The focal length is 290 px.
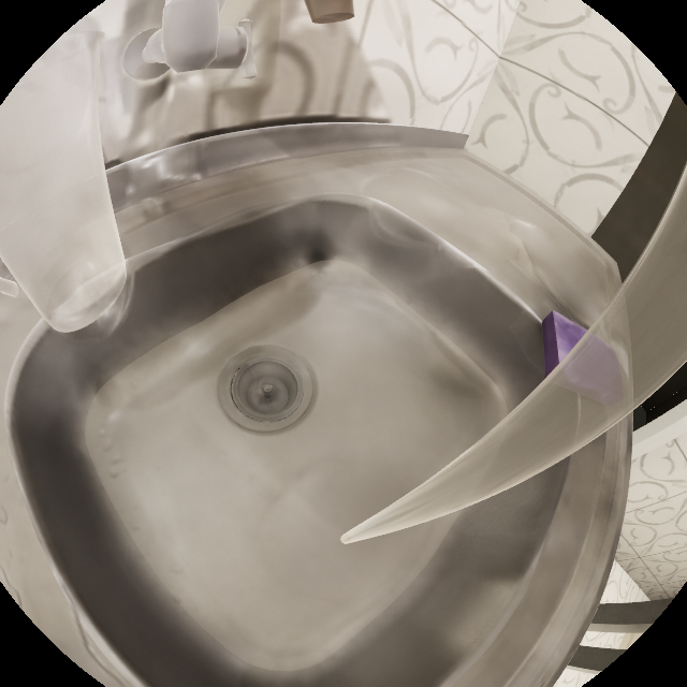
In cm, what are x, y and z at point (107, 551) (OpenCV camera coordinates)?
(-16.4, 14.5, 11.4)

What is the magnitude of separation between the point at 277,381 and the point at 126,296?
17.4 cm

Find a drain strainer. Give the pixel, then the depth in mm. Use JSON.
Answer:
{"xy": [277, 381], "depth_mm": 296}

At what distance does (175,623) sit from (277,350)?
27.3 centimetres

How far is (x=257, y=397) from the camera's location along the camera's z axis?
0.281 metres

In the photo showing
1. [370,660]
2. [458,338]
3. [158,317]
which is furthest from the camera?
[458,338]

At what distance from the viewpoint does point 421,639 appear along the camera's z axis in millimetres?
109

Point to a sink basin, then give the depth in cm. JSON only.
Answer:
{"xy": [214, 272], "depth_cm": 25.9}

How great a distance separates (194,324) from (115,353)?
0.290 feet

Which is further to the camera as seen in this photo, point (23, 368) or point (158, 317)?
point (158, 317)

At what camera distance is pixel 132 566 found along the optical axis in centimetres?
12.3

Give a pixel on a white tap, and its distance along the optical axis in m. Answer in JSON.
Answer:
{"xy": [202, 53], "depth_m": 0.070}

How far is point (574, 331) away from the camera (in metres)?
0.213

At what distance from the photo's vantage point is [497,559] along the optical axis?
0.135m

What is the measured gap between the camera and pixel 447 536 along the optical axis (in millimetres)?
194

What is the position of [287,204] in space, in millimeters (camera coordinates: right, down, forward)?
(-60, -148, 277)

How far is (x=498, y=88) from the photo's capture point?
46.6 centimetres

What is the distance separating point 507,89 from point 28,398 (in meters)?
1.027

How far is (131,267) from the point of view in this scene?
0.188 m

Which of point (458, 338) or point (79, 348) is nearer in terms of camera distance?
point (79, 348)
